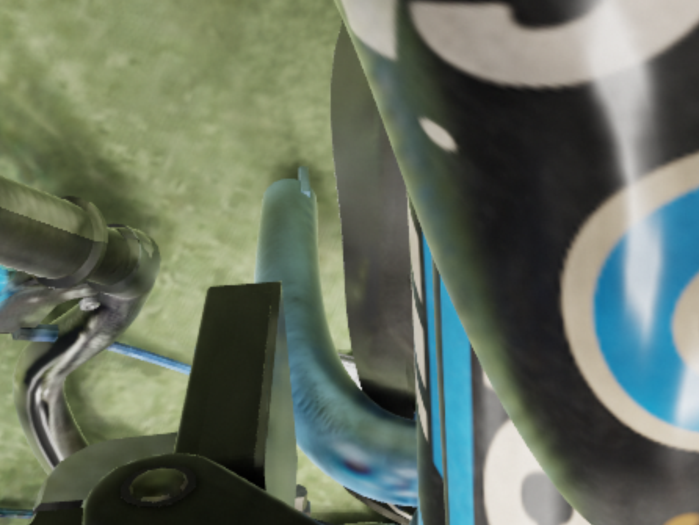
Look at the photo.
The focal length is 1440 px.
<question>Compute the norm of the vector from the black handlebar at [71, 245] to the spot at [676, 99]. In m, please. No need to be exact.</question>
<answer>0.46 meters.</answer>
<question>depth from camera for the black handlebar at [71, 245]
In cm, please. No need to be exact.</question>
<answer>56 centimeters.</answer>
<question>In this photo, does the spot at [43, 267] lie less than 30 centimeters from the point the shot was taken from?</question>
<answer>Nope.</answer>
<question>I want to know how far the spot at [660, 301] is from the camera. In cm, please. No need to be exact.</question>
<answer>14 centimeters.</answer>
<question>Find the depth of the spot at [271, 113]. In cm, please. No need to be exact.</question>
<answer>62 centimeters.</answer>
